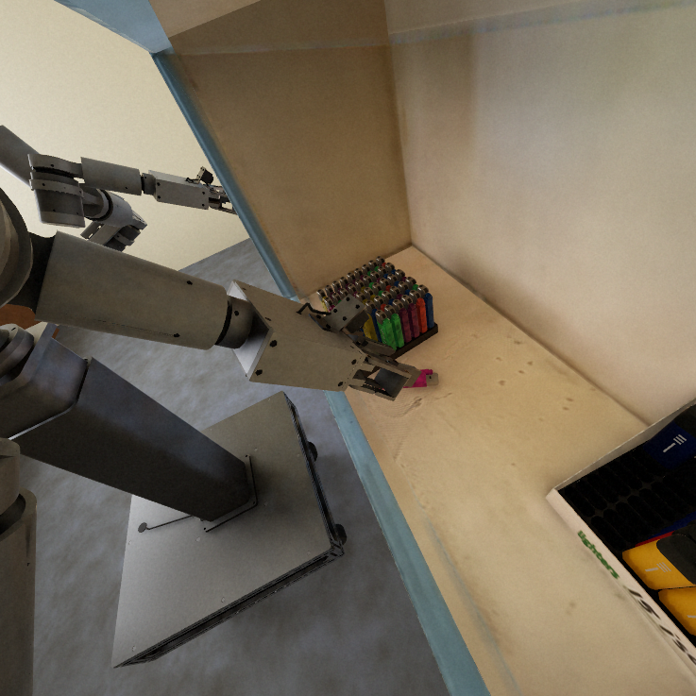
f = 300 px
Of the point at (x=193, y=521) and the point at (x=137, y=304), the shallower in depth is the point at (x=137, y=304).
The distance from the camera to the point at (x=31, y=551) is 126 mm.
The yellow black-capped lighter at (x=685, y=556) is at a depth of 172 mm.
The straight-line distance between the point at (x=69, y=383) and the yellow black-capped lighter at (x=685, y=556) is 743 mm.
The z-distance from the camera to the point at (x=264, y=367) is 201 mm.
